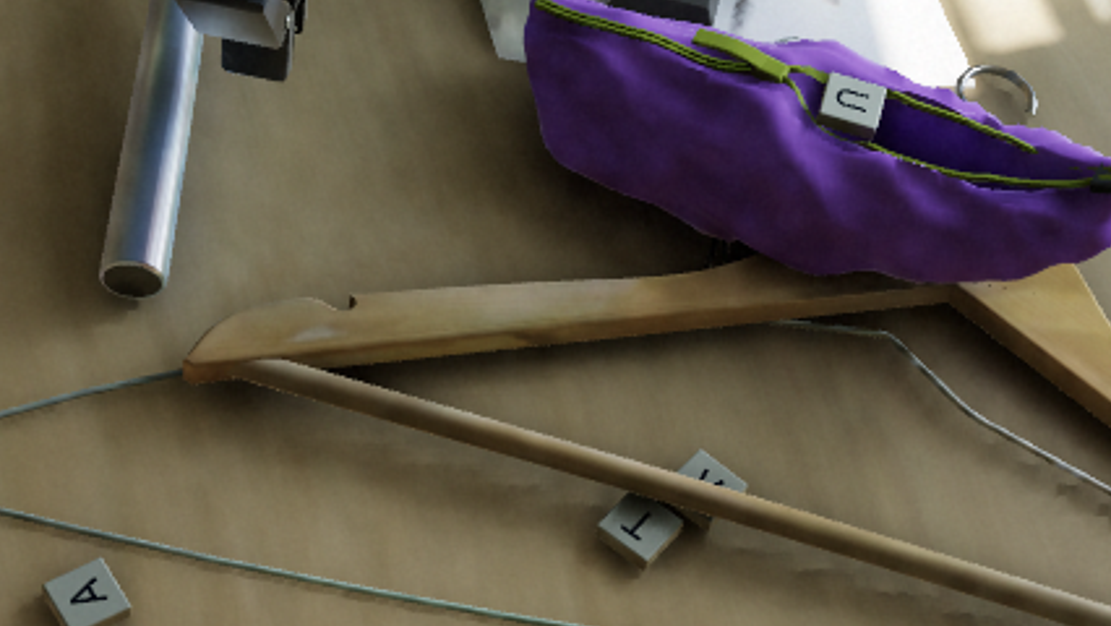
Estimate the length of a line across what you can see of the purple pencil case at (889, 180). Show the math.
True size ~ 19.7 cm
Edge pixels: (524, 53), (1097, 253)
Apparent size = sqrt((1097 - 524)**2 + (253 - 53)**2) = 607 px
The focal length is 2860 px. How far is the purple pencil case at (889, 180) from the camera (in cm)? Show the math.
Distance = focal length * true size / apparent size = 2860 * 19.7 / 607 = 92.8 cm
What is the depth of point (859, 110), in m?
0.905
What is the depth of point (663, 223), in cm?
93.7
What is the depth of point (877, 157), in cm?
89.6
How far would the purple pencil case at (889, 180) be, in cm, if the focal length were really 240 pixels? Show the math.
Distance = focal length * true size / apparent size = 240 * 19.7 / 607 = 7.8 cm
